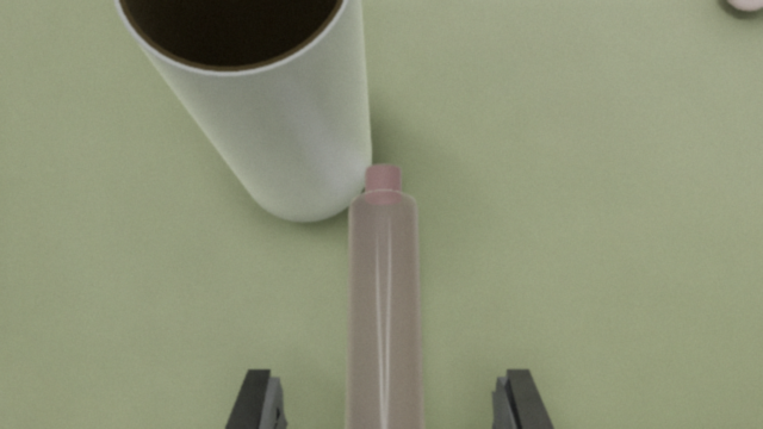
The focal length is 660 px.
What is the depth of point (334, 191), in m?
0.179
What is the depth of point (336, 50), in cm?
11.4
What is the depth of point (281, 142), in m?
0.134
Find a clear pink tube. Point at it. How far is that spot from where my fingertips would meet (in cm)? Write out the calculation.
Where the fingertips would meet: at (388, 404), depth ≈ 13.3 cm
Clear pink tube: at (379, 325), depth ≈ 17.3 cm
Ahead = object depth − fingertip depth = 17.3 − 13.3 = 4.0 cm
Right of the fingertips ≈ -0.2 cm
Down from the fingertips ≈ -0.9 cm
Straight-line distance = √(ahead² + right² + down²) = √(4.0² + (-0.2)² + (-0.9)²) = 4.1 cm
